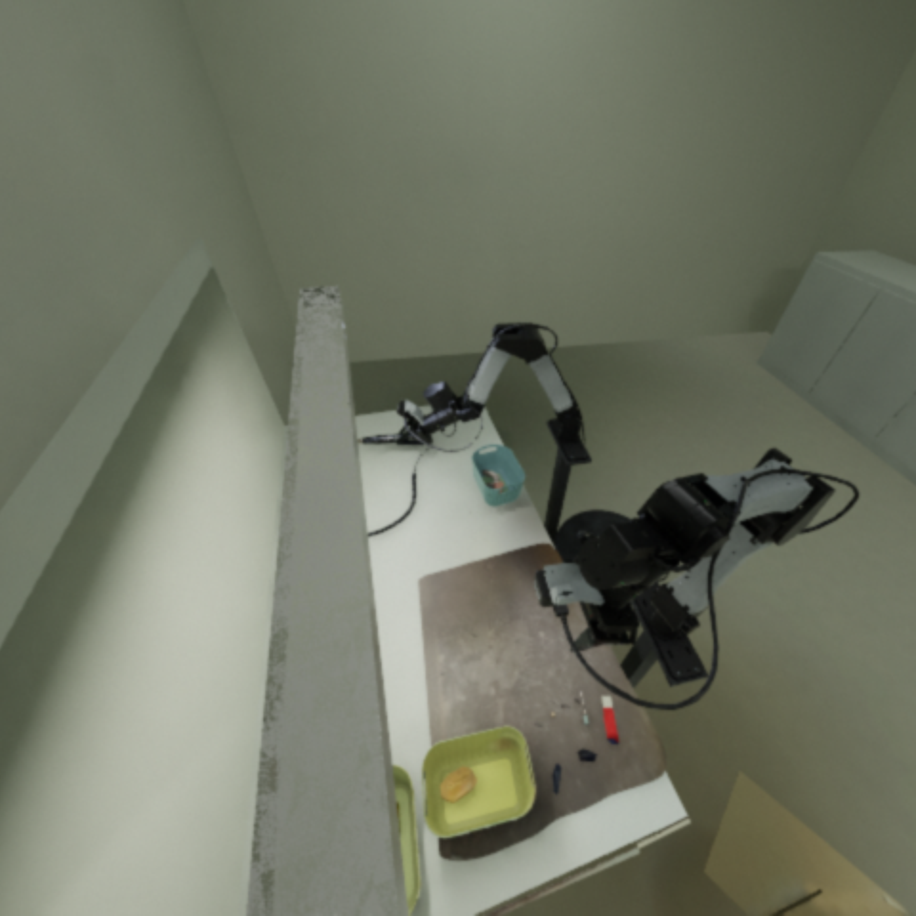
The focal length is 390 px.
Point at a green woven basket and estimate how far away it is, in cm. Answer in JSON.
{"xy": [489, 804], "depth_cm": 63.1}
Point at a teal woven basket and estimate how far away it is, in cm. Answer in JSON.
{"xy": [502, 464], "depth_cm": 116.4}
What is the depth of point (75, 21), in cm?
107.5
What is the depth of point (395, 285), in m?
2.678
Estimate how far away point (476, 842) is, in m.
0.600
